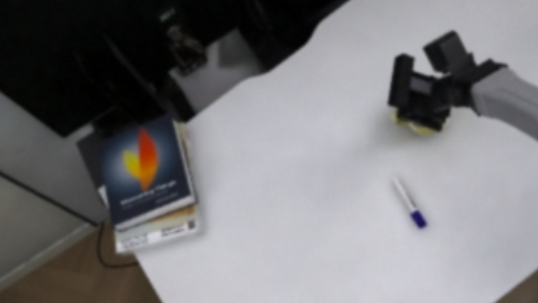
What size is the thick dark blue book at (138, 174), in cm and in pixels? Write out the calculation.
Actual span: about 20.8 cm
Edge pixels: (104, 188), (186, 156)
Span in the image = sqrt((186 - 104)^2 + (188 - 156)^2) = 88 px
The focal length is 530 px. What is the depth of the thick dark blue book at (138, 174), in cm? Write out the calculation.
Depth = focal length * actual span / span in the image = 530 * 20.8 / 88 = 125.3 cm
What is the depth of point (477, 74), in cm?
81.9
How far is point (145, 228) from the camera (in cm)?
124.8
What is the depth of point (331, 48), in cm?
133.8
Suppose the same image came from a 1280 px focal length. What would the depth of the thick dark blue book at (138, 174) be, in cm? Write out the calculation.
Depth = focal length * actual span / span in the image = 1280 * 20.8 / 88 = 302.5 cm
